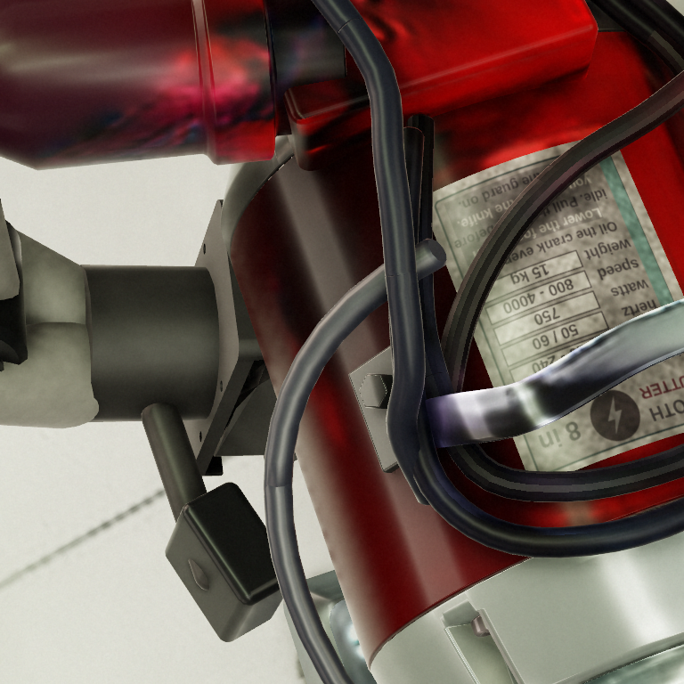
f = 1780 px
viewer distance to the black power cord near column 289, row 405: 40.1 cm
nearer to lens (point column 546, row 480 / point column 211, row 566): point column 546, row 480
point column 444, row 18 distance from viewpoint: 42.4 cm
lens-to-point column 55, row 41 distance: 40.4 cm
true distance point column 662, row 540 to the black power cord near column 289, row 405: 8.9 cm
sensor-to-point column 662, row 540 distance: 40.1 cm
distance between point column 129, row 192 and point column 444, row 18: 59.9 cm
